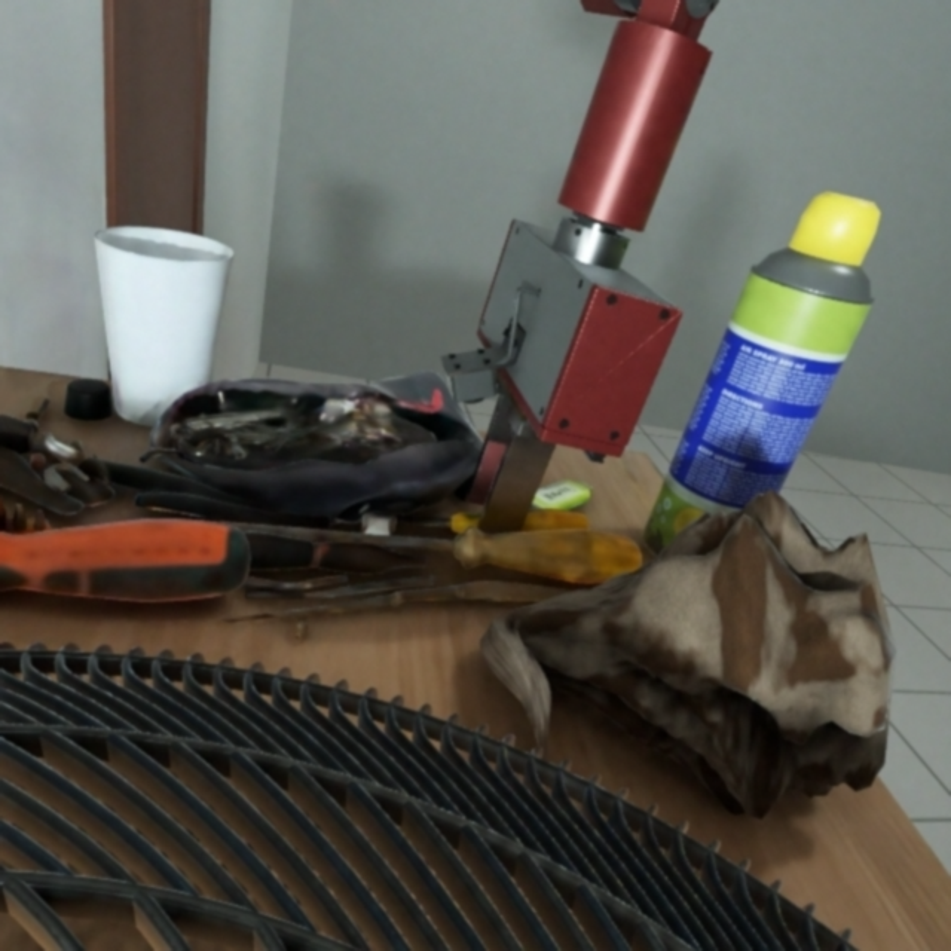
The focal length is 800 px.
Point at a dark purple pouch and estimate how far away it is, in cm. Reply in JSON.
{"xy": [403, 482], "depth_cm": 43.5}
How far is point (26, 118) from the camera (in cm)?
73.6
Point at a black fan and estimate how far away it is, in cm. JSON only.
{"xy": [228, 734], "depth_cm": 19.2}
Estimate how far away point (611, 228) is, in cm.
39.2
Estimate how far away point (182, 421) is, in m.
0.484
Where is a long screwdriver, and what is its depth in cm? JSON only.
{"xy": [604, 549], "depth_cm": 44.1}
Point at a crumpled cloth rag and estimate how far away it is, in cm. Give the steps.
Position in the image: (737, 627)
Edges: (661, 552), (746, 813)
Span in the image = sqrt((746 - 661)^2 + (813 - 552)^2) = 274 px
Real span: about 10.2 cm
Depth = focal length * real span / span in the image = 800 * 10.2 / 274 = 29.8 cm
